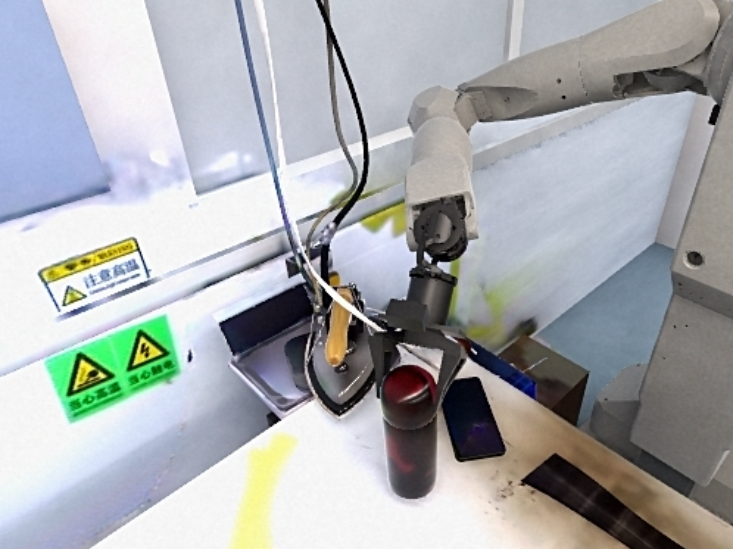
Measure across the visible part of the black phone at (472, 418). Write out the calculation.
True span ≈ 7.9 cm
Edges: (446, 426), (492, 413)
Apparent span = sqrt((492 - 446)^2 + (426 - 413)^2) = 48 px
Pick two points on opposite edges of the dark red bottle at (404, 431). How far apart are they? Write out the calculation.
True span ≈ 6.6 cm
Edges: (384, 431), (437, 431)
Apparent span = 437 - 384 = 53 px
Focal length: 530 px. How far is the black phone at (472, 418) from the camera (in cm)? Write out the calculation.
Depth = focal length * true span / apparent span = 530 * 7.9 / 48 = 87.2 cm
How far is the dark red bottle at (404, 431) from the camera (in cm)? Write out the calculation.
Depth = focal length * true span / apparent span = 530 * 6.6 / 53 = 66.0 cm
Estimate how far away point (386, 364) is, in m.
0.681
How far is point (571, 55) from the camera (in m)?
0.868
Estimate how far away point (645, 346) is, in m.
2.111
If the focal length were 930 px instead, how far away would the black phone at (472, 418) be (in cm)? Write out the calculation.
Depth = focal length * true span / apparent span = 930 * 7.9 / 48 = 153.1 cm
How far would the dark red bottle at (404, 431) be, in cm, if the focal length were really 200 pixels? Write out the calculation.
Depth = focal length * true span / apparent span = 200 * 6.6 / 53 = 24.9 cm
